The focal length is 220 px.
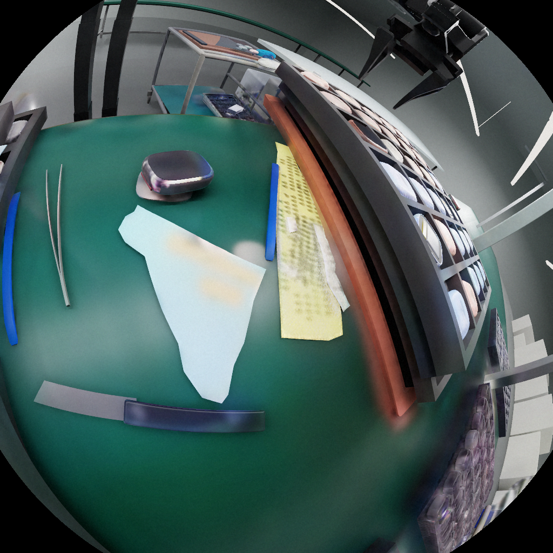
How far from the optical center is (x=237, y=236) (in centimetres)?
18.4

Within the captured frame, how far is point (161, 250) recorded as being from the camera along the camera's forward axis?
0.15 meters

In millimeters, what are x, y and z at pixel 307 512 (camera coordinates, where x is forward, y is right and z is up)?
(110, 26, -194)

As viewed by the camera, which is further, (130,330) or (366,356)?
(366,356)

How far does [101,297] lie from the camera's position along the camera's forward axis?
0.11 meters

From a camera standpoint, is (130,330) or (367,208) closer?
(130,330)

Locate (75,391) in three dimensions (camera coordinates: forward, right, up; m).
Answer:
(0.082, -0.118, -0.068)

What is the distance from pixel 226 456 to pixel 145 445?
0.173 feet

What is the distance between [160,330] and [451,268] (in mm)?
243

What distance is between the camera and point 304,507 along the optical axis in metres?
0.11

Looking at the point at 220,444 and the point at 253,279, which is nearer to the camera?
the point at 220,444

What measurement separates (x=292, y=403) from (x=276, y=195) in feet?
0.62

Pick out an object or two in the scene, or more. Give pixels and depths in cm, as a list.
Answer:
- yellow sheet (304, 316): 18.3 cm
- light blue scrap (204, 327): 14.1 cm
- dark blue knife (149, 411): 10.0 cm
- blue stick (270, 256): 18.9 cm

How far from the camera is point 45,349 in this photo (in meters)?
0.08

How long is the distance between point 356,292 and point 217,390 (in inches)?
6.56

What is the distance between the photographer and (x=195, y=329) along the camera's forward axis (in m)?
0.14

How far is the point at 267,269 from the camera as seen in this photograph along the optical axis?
0.609ft

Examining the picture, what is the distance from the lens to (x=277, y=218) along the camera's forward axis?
0.21 m
